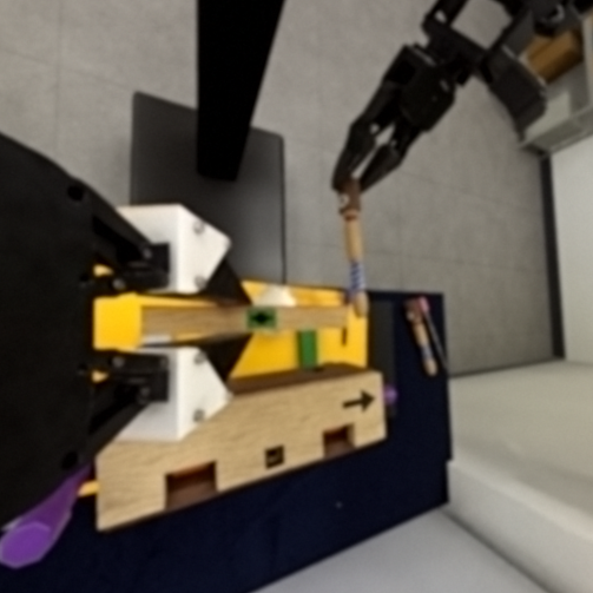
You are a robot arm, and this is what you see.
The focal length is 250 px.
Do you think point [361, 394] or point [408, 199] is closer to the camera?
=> point [361, 394]
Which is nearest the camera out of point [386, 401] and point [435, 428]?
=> point [386, 401]
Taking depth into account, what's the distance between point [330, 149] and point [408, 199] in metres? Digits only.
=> 0.666
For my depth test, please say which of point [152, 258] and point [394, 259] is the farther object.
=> point [394, 259]
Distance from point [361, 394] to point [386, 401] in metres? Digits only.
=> 0.059
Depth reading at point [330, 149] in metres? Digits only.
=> 1.553
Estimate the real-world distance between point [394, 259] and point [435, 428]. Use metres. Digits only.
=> 1.205
